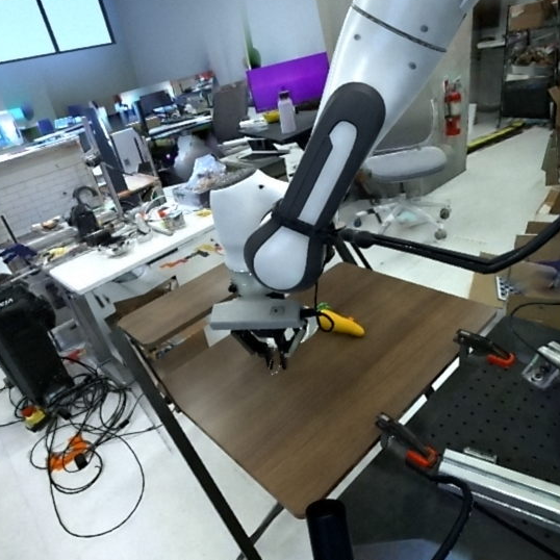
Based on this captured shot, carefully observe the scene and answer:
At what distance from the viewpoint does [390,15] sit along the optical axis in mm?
404

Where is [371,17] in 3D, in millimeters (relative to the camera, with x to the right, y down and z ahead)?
(88, -256, 423)

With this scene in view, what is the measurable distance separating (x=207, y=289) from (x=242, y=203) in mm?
433

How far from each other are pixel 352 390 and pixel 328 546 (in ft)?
1.867

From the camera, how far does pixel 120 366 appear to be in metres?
2.048

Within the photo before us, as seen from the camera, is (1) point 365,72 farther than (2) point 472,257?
Yes

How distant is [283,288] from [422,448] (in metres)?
0.336

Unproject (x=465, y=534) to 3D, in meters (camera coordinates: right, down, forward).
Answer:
(0.239, 0.328, 0.556)

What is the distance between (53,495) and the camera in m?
1.552

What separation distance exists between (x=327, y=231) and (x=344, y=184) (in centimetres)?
5.5

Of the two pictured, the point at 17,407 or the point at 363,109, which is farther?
the point at 17,407

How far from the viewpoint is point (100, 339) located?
205.4 cm

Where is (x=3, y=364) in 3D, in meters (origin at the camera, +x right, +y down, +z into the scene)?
(-1.269, 0.389, 1.936)

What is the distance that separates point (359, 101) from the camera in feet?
1.381

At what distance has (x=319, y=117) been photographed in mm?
450

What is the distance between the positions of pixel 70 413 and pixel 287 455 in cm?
154.0

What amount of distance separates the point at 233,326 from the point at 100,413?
60.37 inches

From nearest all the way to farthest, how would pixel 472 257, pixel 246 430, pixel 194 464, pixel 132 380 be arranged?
pixel 472 257 → pixel 246 430 → pixel 194 464 → pixel 132 380

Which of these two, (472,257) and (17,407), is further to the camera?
(17,407)

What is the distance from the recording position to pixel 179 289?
99.9cm

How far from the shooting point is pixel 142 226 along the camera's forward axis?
80.24 inches

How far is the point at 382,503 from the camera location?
0.609 meters

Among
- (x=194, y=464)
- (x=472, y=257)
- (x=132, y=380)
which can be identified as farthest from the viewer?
(x=132, y=380)
